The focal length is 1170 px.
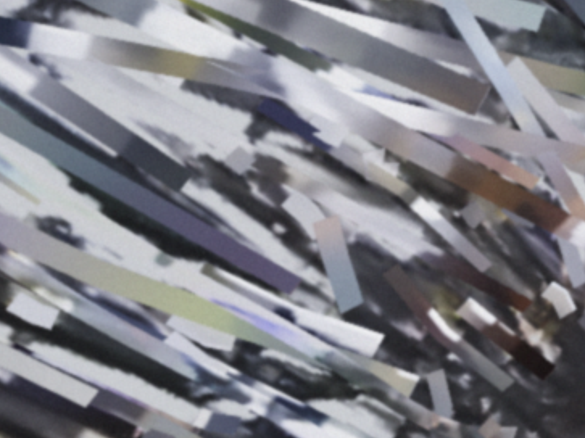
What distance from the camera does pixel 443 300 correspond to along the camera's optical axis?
19.0 cm

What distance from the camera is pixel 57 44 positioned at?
15.3cm

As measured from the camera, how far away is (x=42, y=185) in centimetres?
16.0

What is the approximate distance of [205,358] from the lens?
18.0 cm

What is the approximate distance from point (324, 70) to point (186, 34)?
0.021 metres

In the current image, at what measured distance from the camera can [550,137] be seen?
0.183 meters

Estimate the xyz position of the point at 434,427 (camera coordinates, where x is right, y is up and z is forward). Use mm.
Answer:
(25, -36, 200)

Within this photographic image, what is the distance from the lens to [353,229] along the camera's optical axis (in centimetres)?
17.9

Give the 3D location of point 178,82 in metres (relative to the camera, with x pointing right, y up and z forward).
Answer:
(-0.016, 0.018, 0.160)

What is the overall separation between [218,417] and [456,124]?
6.0cm

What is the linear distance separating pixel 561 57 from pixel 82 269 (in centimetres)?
7.8

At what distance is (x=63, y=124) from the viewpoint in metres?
0.159

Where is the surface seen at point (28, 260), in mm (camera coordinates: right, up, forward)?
(-37, -6, 166)

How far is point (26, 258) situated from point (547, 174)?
0.267ft

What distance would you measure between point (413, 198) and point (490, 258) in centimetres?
2.0

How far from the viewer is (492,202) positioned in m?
0.183

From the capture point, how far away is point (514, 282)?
0.633ft
